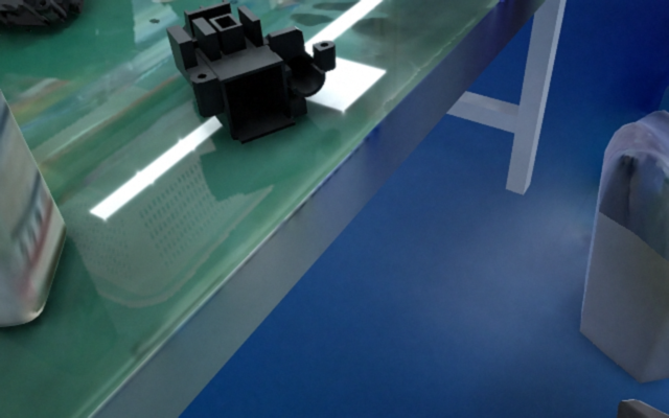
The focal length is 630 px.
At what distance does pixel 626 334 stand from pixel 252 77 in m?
0.862

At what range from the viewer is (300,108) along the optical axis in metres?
0.307

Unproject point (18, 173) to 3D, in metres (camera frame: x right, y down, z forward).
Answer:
(-0.110, -0.012, 0.220)

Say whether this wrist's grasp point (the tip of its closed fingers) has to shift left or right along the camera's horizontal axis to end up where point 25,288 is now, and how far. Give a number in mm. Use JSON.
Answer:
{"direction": "left", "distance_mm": 110}

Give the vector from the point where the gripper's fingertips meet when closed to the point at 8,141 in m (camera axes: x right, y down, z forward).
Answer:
(-0.114, -0.064, 0.107)

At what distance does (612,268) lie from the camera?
0.920m

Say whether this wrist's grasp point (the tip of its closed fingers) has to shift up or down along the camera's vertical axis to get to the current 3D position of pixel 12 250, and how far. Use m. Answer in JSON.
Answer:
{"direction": "up", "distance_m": 0.027}

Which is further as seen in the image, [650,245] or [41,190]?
[650,245]

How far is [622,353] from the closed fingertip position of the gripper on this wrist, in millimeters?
1040

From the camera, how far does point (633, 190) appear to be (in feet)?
2.610

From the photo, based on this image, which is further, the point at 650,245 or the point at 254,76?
the point at 650,245

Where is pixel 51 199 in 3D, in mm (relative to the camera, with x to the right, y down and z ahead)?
(-110, -4, 246)

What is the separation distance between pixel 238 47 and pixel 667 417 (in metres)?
0.247

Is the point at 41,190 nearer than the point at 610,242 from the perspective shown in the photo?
Yes

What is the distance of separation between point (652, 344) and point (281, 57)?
2.788 ft

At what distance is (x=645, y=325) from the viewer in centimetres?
92.6

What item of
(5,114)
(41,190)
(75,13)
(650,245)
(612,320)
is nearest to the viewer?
(5,114)

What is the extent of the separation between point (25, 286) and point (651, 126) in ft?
2.786

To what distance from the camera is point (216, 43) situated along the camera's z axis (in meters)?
0.288

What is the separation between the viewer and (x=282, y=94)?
30.4 centimetres

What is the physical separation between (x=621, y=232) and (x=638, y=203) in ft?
0.232

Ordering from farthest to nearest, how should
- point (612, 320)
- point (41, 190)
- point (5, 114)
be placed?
point (612, 320)
point (41, 190)
point (5, 114)

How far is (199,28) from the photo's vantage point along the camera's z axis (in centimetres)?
28.9

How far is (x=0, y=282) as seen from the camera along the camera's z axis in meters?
0.210

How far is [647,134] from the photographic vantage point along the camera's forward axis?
2.722ft

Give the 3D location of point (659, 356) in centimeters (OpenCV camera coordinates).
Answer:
(49.4, 22.5, 96.4)
